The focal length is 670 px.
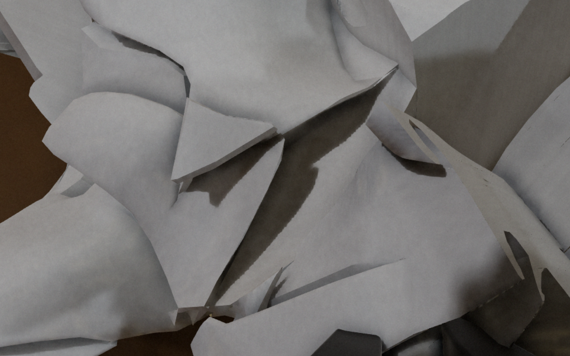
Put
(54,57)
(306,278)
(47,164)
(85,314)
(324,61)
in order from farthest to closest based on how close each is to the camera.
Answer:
(47,164)
(54,57)
(85,314)
(324,61)
(306,278)

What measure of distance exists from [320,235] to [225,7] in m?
0.044

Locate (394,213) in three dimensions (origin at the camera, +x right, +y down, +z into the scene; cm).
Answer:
(1.6, 0.5, 9.6)

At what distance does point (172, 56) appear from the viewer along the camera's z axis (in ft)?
0.395

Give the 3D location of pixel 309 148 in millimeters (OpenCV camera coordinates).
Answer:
(5, -6, 130)

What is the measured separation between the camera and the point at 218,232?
12.6 cm

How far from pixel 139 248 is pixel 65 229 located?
0.057ft

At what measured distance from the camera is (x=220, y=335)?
116mm

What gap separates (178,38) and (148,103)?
1.4 centimetres

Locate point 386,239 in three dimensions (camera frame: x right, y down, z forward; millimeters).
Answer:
(15, 9, 97)

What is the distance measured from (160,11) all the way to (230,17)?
12 mm

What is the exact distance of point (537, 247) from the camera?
105mm

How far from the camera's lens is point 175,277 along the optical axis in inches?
5.60

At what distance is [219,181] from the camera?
0.124 metres

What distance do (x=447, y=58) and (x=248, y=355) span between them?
61 millimetres

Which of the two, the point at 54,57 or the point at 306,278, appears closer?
the point at 306,278

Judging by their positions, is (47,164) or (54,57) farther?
(47,164)

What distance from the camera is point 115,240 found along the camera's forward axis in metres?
0.158

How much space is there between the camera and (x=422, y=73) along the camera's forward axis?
4.45 inches

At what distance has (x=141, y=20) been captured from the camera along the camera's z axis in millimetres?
120

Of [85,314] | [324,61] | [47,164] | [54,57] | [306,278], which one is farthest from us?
[47,164]

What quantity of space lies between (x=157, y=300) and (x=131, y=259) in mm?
14

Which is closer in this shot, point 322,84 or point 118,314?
point 322,84
